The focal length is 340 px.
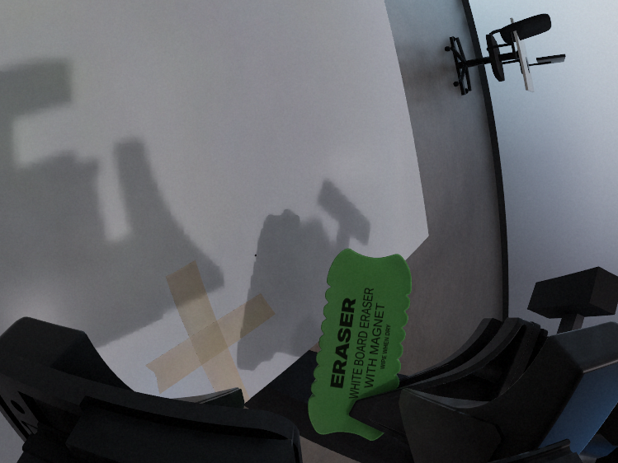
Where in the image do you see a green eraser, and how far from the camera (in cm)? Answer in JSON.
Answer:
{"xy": [373, 327], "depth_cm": 21.1}

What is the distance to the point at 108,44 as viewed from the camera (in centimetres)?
17.0

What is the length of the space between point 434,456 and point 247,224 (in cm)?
20.8

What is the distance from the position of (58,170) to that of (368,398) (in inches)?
8.98

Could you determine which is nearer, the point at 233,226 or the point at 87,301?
the point at 87,301

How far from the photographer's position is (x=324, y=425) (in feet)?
0.655

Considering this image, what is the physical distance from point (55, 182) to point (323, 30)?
0.300 m

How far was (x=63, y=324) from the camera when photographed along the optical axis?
161 millimetres

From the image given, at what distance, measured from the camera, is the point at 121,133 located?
186 millimetres

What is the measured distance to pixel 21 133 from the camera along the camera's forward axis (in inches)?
5.45

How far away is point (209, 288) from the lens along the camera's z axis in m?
0.239

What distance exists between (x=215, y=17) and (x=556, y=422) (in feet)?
0.979

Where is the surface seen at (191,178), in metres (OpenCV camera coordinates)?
(-0.081, -0.035, 0.227)

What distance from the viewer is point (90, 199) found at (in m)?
0.174

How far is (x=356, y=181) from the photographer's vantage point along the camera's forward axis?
14.74 inches

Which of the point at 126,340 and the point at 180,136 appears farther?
the point at 180,136

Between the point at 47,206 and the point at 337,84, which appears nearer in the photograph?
the point at 47,206

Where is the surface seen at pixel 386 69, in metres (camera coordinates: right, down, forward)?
(0.105, -0.223, 0.428)
